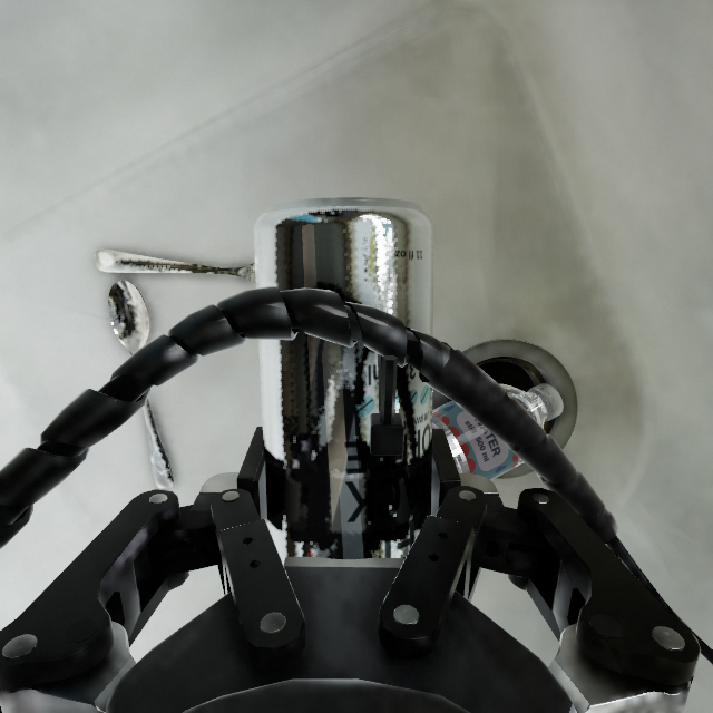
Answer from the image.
> fingers to the silver utensil located at [145, 265] how far
In centimetres, please.
roughly 26.5 cm
